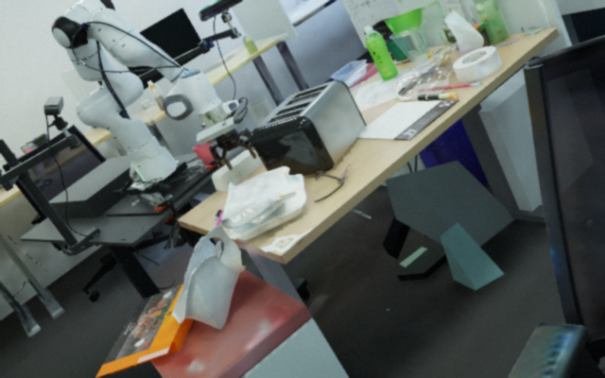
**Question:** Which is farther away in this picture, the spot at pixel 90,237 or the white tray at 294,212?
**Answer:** the spot at pixel 90,237

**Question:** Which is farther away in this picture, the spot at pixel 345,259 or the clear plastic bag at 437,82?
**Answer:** the spot at pixel 345,259

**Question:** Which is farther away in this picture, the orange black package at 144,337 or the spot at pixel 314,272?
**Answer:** the spot at pixel 314,272

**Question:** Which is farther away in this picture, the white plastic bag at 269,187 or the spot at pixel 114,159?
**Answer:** the spot at pixel 114,159

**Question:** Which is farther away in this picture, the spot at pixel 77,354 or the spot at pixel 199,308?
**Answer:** the spot at pixel 77,354

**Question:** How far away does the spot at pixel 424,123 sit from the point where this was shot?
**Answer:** 1.82 m

